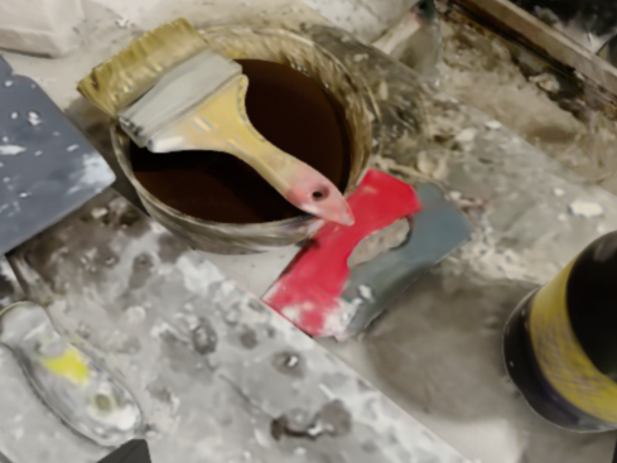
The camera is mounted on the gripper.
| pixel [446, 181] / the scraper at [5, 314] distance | 0.319m |
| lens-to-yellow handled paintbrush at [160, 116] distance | 0.399m |
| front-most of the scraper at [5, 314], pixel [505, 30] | the scraper at [5, 314] |
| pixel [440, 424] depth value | 0.377m |
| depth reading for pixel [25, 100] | 0.418m |
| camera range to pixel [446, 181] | 0.465m |
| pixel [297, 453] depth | 0.341m |
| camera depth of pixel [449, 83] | 1.479m |
